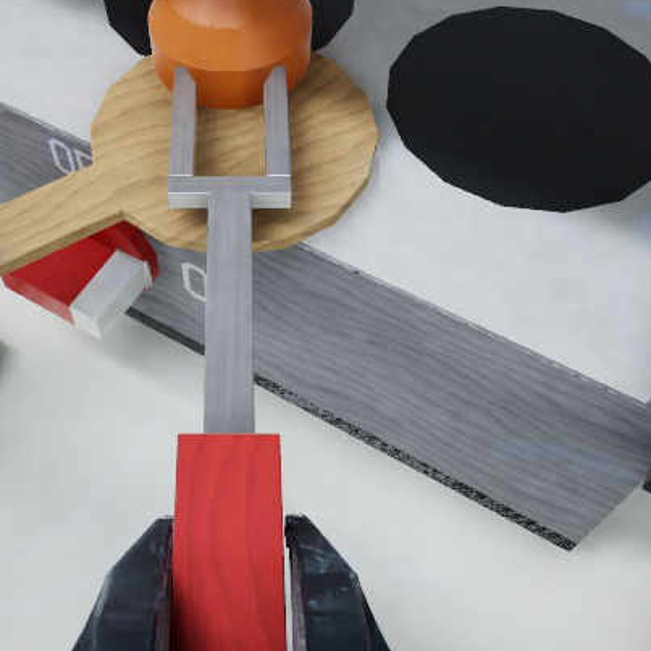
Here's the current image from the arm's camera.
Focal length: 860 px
1. How far does the TCP still need to travel forward to reach the level of the orange faceted dome in cm? Digits only.
10
